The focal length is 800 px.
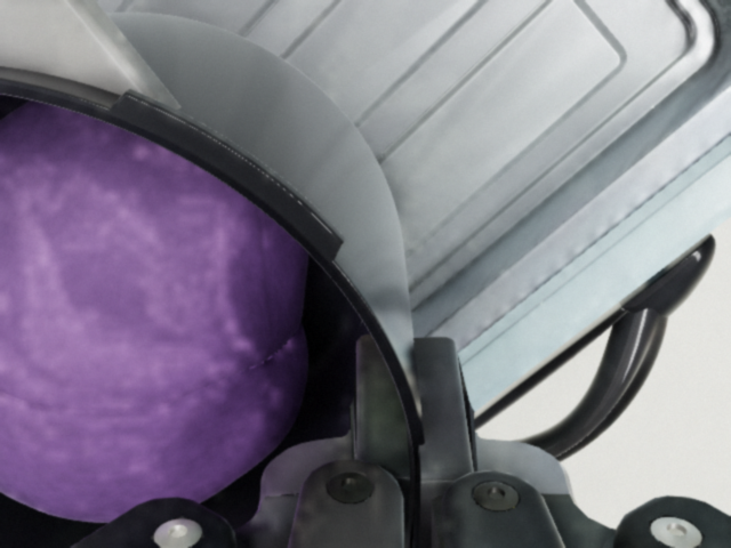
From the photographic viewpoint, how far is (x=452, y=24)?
19.1cm

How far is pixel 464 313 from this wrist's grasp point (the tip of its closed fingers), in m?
0.080

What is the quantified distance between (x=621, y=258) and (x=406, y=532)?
5.06 inches

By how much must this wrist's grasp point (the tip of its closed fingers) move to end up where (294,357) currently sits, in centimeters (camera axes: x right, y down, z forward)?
(-2.0, -0.3, 1.7)

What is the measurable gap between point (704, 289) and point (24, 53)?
409 millimetres

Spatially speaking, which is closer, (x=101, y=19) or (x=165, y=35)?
(x=101, y=19)

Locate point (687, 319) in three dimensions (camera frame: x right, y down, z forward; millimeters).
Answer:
(177, 25, 439)

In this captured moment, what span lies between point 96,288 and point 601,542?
0.083 meters

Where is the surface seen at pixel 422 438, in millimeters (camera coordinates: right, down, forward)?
(7, 21, 102)

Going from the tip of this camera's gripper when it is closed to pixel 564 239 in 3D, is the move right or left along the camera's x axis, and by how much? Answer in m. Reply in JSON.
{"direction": "right", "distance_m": 0.044}

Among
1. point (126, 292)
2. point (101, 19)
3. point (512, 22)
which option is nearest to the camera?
point (101, 19)

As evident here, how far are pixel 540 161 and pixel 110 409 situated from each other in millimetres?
127

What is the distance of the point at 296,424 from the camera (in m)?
0.194

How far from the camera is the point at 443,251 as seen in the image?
217 mm

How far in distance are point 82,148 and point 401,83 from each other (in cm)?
9.2

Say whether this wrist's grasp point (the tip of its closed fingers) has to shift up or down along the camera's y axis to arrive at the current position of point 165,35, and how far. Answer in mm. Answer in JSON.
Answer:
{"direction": "up", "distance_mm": 57}

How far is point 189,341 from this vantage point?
129 millimetres

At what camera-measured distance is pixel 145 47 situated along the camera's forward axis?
0.116 metres

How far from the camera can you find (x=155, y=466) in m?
0.137

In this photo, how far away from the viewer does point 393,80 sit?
197mm

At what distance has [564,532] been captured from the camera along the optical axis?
9.1 cm

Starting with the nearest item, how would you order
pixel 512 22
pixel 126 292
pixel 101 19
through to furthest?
1. pixel 101 19
2. pixel 126 292
3. pixel 512 22

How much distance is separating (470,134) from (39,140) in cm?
10.8

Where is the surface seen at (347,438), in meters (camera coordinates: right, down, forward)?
(-0.002, 0.022, 0.106)

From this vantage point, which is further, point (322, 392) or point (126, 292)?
point (322, 392)

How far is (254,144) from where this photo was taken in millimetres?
100
